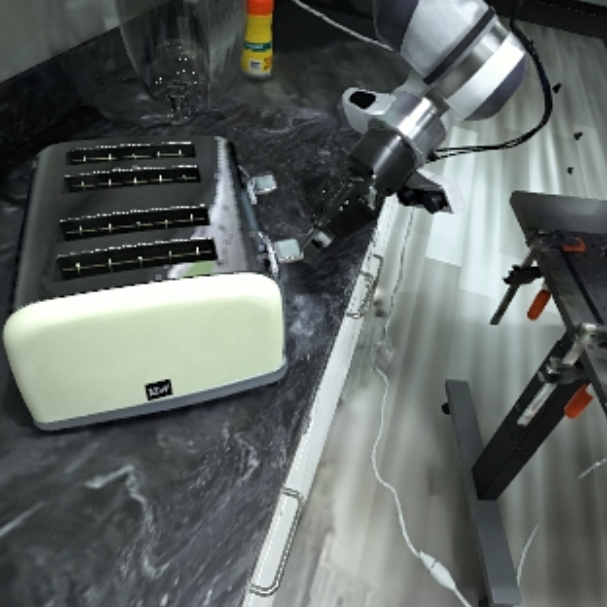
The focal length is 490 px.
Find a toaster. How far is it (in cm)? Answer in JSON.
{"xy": [100, 232], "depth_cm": 47.8}
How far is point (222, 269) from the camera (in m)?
0.439
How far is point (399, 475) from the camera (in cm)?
132.8
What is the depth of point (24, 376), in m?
0.416
